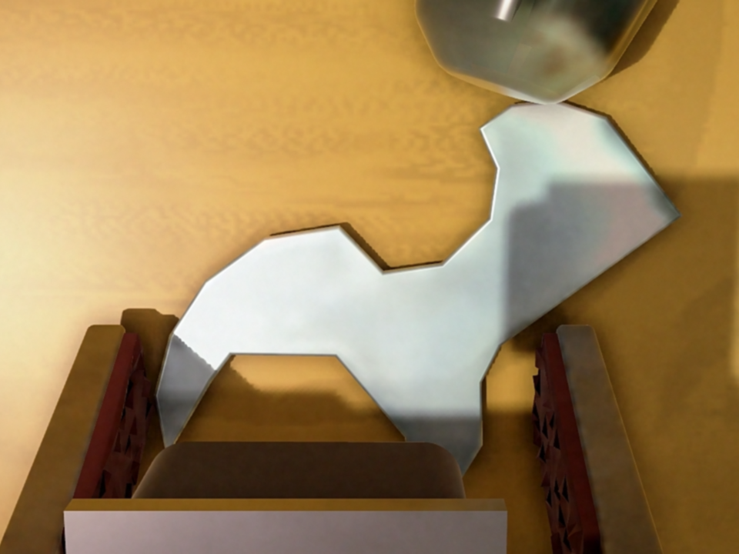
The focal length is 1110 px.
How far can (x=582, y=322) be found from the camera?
0.554 feet

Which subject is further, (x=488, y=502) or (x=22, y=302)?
(x=22, y=302)

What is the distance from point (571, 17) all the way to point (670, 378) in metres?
0.064

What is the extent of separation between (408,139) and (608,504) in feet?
0.204

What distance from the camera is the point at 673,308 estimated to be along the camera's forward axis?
16.8cm

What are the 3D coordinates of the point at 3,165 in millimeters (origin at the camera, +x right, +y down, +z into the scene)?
(-55, -17, 167)

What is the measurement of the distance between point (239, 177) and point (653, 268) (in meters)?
0.064

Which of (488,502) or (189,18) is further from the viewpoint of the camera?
(189,18)

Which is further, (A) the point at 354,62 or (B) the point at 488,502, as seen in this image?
(A) the point at 354,62

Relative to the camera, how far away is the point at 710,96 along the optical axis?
16.4 centimetres

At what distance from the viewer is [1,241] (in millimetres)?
169

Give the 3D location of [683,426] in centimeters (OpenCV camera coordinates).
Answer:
(4.8, 2.3, 17.1)

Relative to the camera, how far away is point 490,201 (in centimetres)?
16.4

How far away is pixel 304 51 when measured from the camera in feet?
0.537

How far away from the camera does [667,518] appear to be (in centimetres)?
17.3

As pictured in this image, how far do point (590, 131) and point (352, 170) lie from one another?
1.39 inches

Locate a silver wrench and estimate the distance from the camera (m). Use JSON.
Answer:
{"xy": [381, 332], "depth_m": 0.167}

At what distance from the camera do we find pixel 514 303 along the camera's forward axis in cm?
16.6
